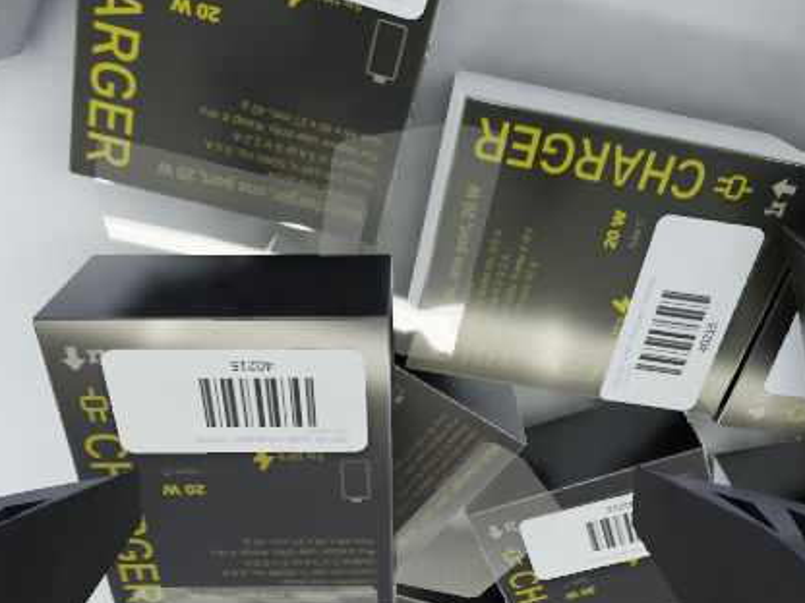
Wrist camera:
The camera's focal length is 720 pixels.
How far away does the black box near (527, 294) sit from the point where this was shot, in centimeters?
About 18.4 centimeters.
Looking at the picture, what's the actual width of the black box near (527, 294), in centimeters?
About 7.7 centimeters.
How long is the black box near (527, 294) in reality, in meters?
About 0.116 meters.
